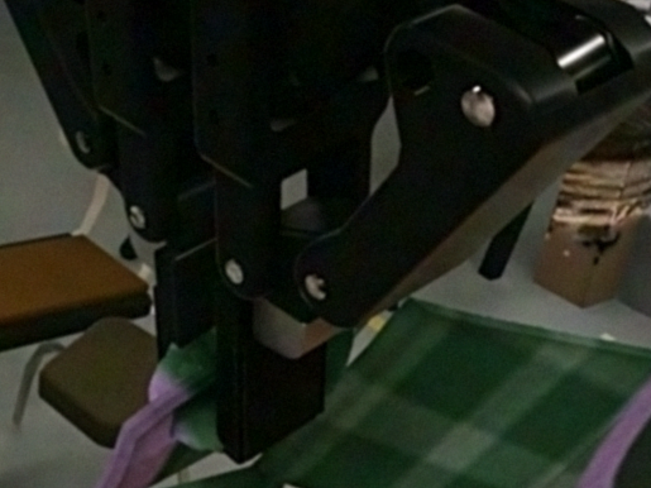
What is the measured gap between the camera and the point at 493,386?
275 millimetres

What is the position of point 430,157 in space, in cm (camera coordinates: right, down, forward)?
(1.3, -1.1, 14.6)

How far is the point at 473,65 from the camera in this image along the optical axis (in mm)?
135

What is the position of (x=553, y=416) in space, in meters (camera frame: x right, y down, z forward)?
(0.056, 0.043, 0.291)

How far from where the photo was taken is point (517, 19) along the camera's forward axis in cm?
14.0

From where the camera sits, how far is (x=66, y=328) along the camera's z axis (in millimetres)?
1854

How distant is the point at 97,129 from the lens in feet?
0.672

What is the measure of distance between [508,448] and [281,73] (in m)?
0.157

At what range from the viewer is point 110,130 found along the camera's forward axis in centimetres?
20.6

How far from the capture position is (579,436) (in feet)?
0.985

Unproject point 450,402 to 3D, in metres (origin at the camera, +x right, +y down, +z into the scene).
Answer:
(0.029, 0.038, 0.274)

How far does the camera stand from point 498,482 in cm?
30.2

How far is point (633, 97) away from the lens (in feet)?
0.479
